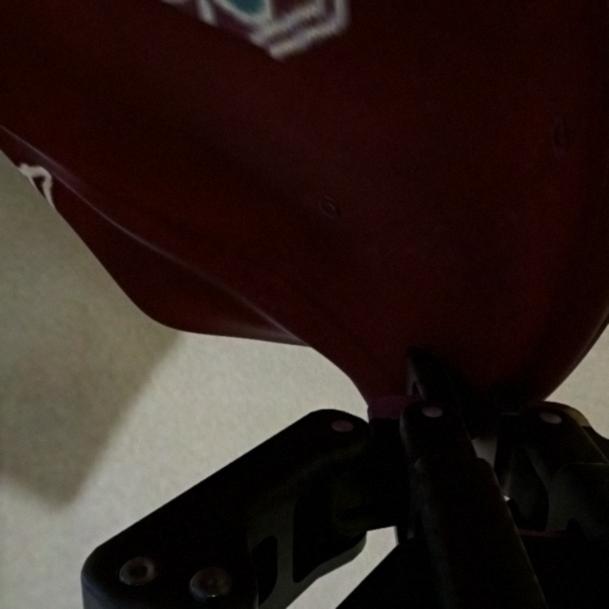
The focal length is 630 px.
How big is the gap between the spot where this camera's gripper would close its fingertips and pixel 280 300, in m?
0.055

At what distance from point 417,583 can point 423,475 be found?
0.057 feet

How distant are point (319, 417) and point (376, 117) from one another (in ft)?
0.200

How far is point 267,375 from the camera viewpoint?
0.487 m

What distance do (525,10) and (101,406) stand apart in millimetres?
323

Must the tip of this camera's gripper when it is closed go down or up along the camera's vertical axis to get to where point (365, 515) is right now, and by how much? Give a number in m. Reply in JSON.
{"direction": "down", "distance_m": 0.021}

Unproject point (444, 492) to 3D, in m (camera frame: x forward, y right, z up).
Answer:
(0.092, 0.020, -0.027)

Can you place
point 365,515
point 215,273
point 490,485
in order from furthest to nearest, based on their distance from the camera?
point 215,273, point 365,515, point 490,485

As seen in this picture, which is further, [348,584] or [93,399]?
[348,584]

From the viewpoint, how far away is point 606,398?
1.969 ft

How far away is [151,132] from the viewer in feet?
0.562

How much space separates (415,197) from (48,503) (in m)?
0.263

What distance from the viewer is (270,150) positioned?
0.533 ft

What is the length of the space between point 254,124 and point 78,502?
25.2 cm

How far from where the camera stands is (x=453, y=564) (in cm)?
7.8

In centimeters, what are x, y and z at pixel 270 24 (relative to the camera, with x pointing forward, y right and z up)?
(11.9, -0.6, 5.2)

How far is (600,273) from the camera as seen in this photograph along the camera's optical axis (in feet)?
0.419

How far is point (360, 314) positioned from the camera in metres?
0.178

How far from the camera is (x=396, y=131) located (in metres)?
0.129

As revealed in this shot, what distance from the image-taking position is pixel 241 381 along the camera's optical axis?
462 mm

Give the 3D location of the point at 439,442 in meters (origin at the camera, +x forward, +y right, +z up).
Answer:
(0.113, 0.024, -0.024)

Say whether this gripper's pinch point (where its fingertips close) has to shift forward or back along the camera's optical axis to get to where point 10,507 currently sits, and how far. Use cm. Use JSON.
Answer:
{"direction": "forward", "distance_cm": 13.4}

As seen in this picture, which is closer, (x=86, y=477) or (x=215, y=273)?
(x=215, y=273)

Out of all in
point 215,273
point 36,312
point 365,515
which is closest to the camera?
point 365,515

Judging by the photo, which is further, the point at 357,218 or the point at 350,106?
the point at 357,218

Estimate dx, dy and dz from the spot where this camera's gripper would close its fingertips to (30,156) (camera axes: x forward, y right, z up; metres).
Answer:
(0.017, -0.118, 0.063)

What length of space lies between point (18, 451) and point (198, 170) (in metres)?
0.211
